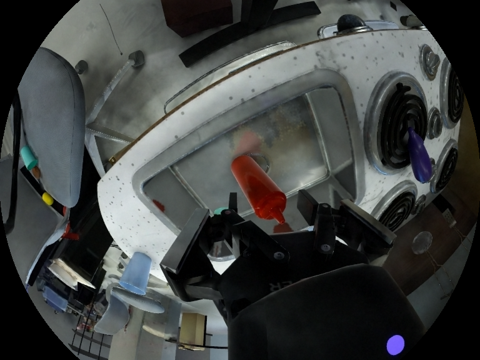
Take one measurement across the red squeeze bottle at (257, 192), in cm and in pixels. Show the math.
True size: about 3.2 cm
Edge pixels: (248, 201), (271, 180)
Size in pixels = sqrt((271 - 248)^2 + (201 - 180)^2) = 31 px
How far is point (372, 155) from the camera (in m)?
0.139
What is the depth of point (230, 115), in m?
0.128
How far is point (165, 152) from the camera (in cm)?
14.3
